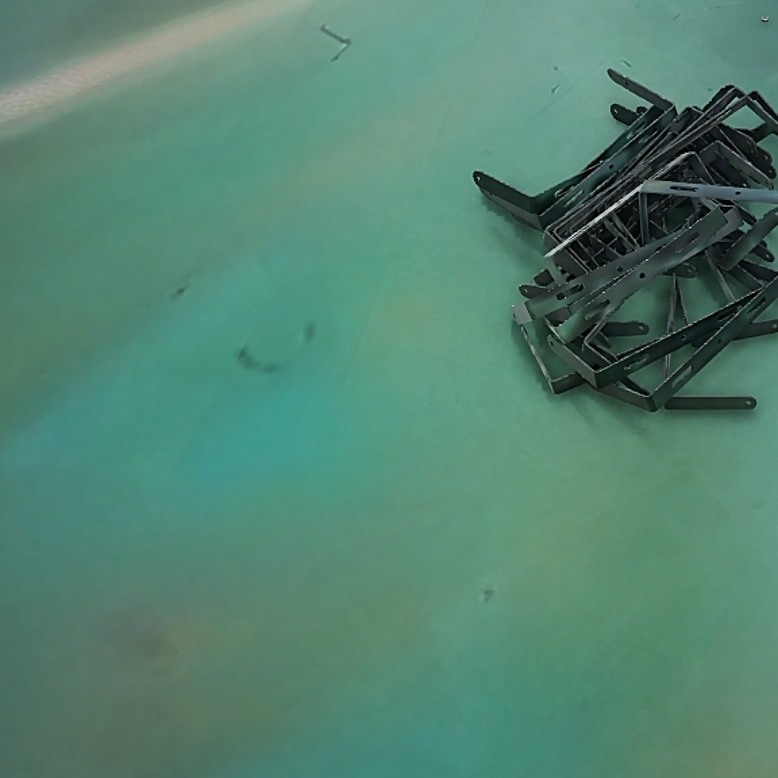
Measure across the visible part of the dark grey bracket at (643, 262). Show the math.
True span ≈ 17.6 cm
Edge pixels: (553, 331), (718, 206)
Span in pixels = √((718 − 553)² + (331 − 206)²) = 207 px
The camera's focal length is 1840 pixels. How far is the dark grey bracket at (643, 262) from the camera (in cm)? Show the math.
Depth = focal length × true span ÷ span in pixels = 1840 × 17.6 ÷ 207 = 156.4 cm
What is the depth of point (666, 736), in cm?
136.1
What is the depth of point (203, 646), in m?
1.473
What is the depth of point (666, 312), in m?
1.632
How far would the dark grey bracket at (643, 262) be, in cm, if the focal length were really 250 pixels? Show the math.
Depth = focal length × true span ÷ span in pixels = 250 × 17.6 ÷ 207 = 21.3 cm
